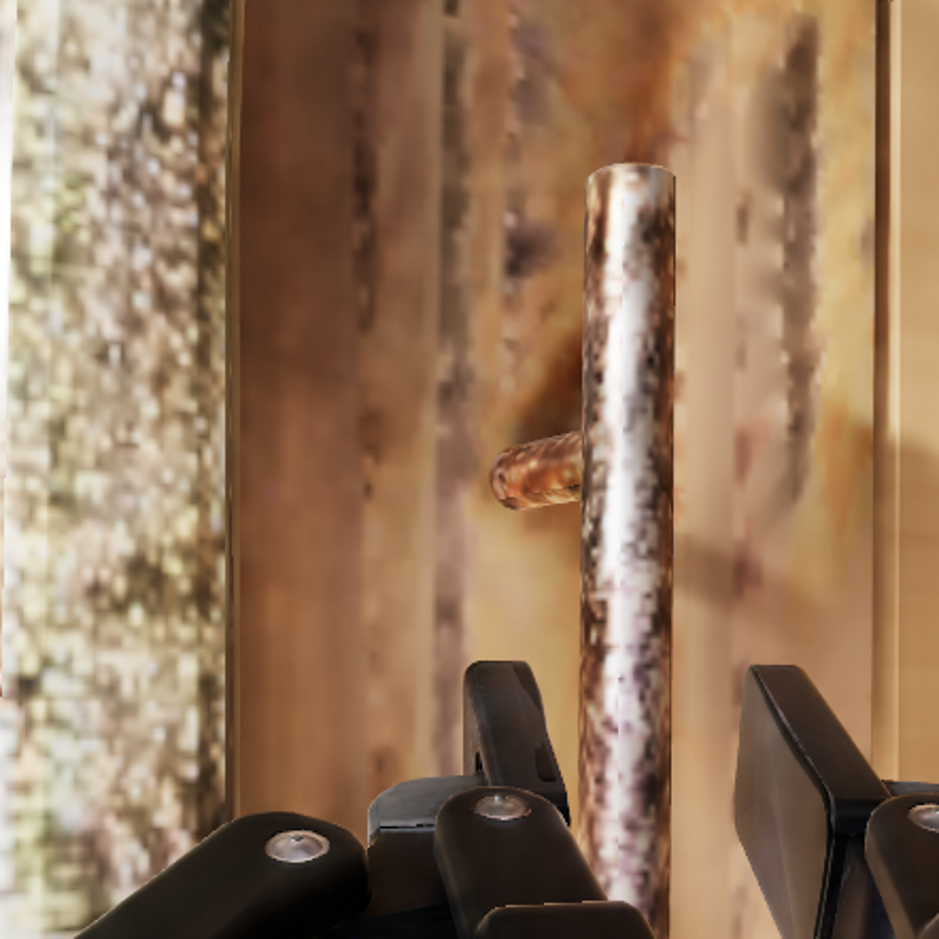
Input: How far to the left or right of where the gripper is pointing is the spot at pixel (491,5)? [mm]
Output: left by 13
Input: How much do I need to move up or down, in my own frame, to center the gripper on the spot at pixel (491,5)? [mm]
Output: up by 87
Input: How far must the end effector move forward until its tips are level with the spot at pixel (491,5)? [mm]
Output: 77
